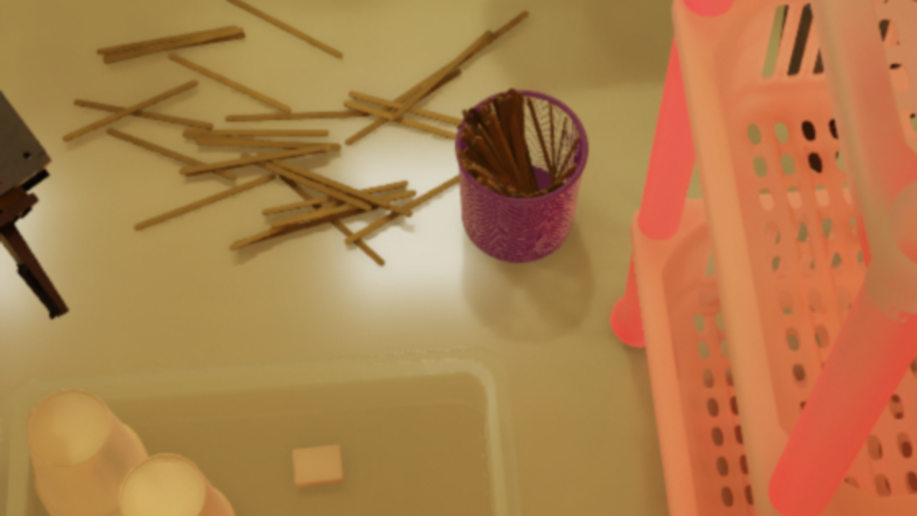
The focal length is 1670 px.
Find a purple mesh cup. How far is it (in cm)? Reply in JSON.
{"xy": [500, 237], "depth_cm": 116.5}
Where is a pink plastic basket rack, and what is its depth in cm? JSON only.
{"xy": [806, 460], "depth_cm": 64.8}
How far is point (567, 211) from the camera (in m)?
1.16
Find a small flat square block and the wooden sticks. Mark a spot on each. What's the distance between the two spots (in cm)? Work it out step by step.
Small flat square block: pixel (326, 457), depth: about 111.0 cm
Wooden sticks: pixel (498, 153), depth: about 115.6 cm
Offset in the image plane: about 23.3 cm
Depth offset = 115.6 - 111.0 = 4.6 cm
Distance = sqrt(offset in the image plane^2 + depth offset^2) = sqrt(23.3^2 + 4.6^2) = 23.7 cm
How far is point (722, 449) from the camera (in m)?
1.07
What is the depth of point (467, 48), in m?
1.28
